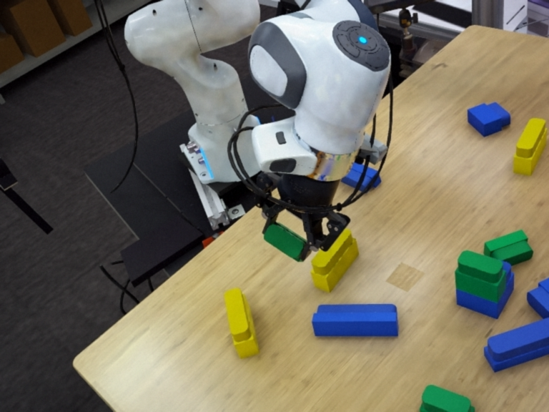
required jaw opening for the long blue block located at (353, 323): 4.9 cm.
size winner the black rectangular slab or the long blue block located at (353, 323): The black rectangular slab.
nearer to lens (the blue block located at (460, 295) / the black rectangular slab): The blue block.
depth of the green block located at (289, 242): 88.4 cm.
